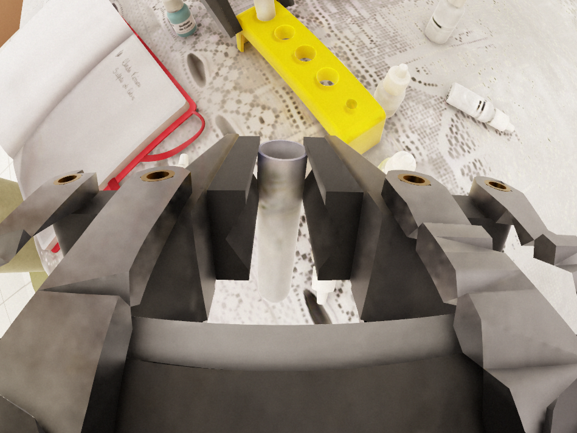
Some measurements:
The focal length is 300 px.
how much to move the arm left or right and up or down so it lines up with the yellow test tube rack at (x=342, y=105)
Report lengths in centimeters. Number only. Use signs: + is right and down.
Answer: (+4.4, -1.3)
sideways and vertical correction to aim the gripper at the teal dropper bottle at (x=182, y=19)? Report lengths in centimeters. Number only. Use signs: + is right and down.
Answer: (-9.4, -9.8)
whats the distance to the white dropper bottle at (x=465, y=100) from the gripper fingers
Report lengths in centimeters. Number only.
Answer: 21.8
Work out how far left or right the open notebook at (x=81, y=83) is from the claw. Report lengths in centimeters. Number only. Count right as positive.
Answer: -22.0
In the gripper's camera frame: up or down to point at the open notebook at (x=81, y=83)?
Answer: up
How much farther forward along the approach axis is the yellow test tube rack at (x=342, y=105) than the fingertips? Report lengths in centimeters. Number only.
Answer: 10.6
With 10 centimetres more along my pointing direction, would I still be short of the teal dropper bottle at (x=182, y=19)? (yes/no)
Answer: Yes.
